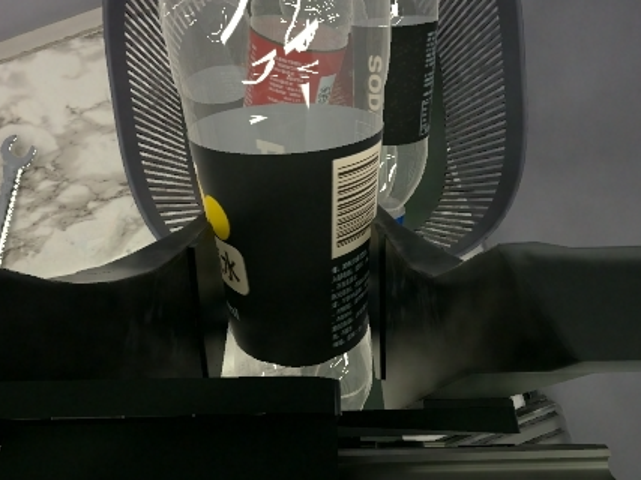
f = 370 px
> what's the real distance the spot at (140,330) to the silver wrench at (0,231)
Tell me briefly.
Straight line: 57.4 centimeters.
> Which is closer to where the photo was taken from, the spot at (395,341) or the silver wrench at (0,231)? Tell me briefly.
That would be the spot at (395,341).
> Range to the grey bin at (481,231)? Tell me briefly.
It's 24.0 centimeters away.
> Distance from camera: which is greater, the spot at (140,330) or the spot at (544,212)? Tell me briefly.
I'd go with the spot at (544,212).
> i need the depth for the spot at (422,42)
Tell me briefly.
About 24.2 centimeters from the camera.
> please estimate depth for the spot at (359,207)
Tell me briefly.
About 11.1 centimeters.
> Which is farther out, the spot at (572,116) or the spot at (254,285)? Tell me briefly.
It would be the spot at (572,116).
> In three-dimensional space, how far apart are the spot at (544,212) and the grey bin at (481,231)? Tell me briefly.
That's roughly 23.8 centimeters.
